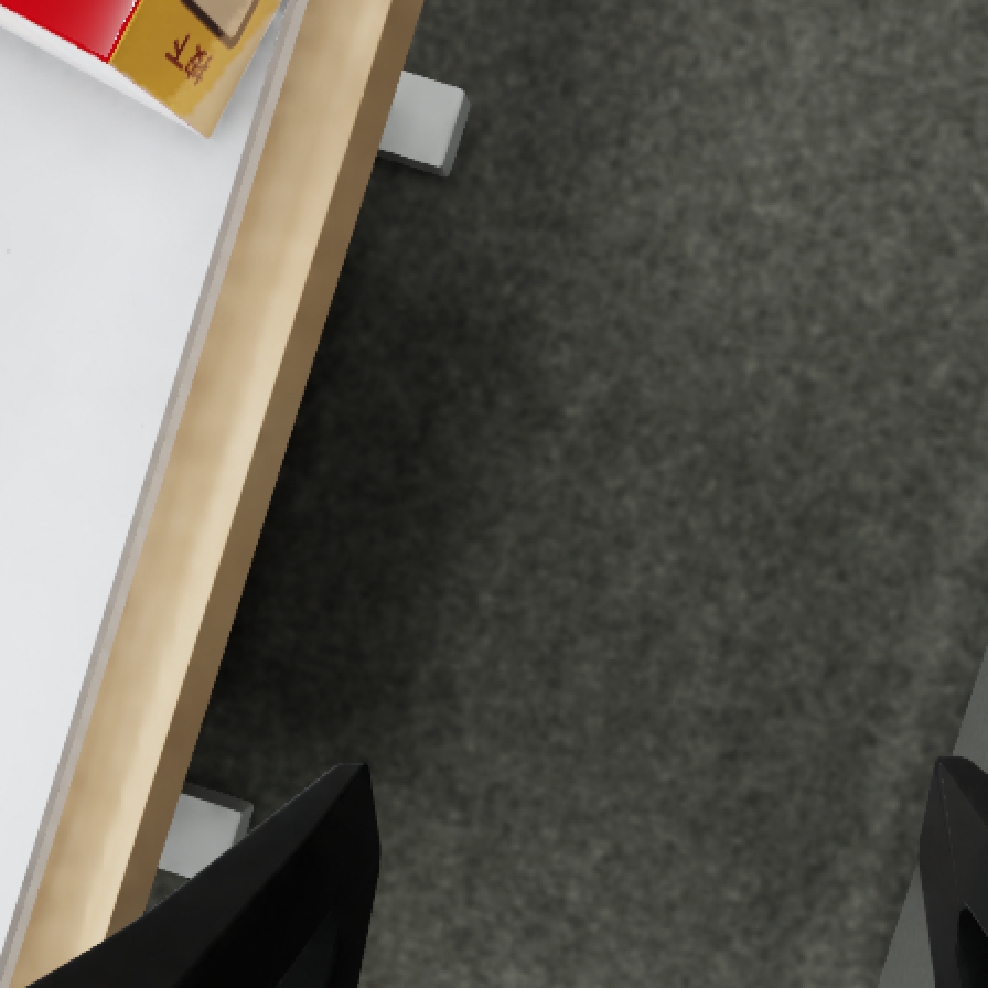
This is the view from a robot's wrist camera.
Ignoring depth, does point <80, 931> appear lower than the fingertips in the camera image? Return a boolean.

True

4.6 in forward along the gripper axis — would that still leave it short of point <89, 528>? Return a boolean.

True

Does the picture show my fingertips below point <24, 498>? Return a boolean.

True

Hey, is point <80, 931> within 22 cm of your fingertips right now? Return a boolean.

False

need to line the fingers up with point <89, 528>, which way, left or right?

left

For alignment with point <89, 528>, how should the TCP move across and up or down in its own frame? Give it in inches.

6.4 to the left and 2.8 down

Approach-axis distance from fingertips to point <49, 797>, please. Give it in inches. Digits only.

5.7

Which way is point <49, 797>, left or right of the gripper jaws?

left

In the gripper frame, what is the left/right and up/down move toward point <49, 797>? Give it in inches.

6.9 to the left and 5.5 down

